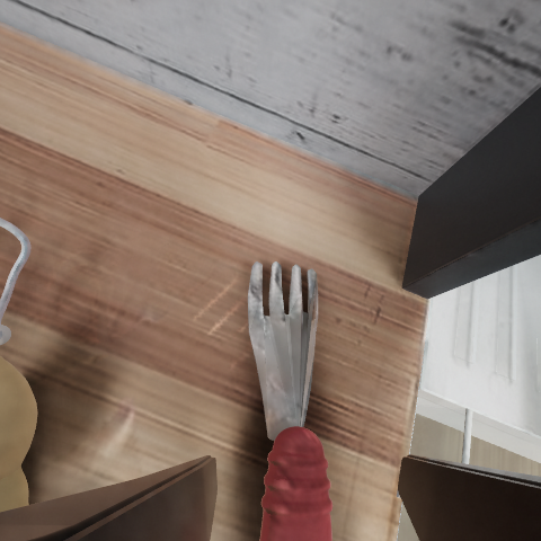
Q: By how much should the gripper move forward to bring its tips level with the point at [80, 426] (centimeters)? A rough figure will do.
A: 1 centimeter
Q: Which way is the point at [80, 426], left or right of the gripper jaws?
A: Left
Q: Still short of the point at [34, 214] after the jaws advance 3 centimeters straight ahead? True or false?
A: True
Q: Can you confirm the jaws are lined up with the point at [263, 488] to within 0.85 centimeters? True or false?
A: False
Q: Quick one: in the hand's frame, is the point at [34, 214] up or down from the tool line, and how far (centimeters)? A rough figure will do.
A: 6 centimeters up
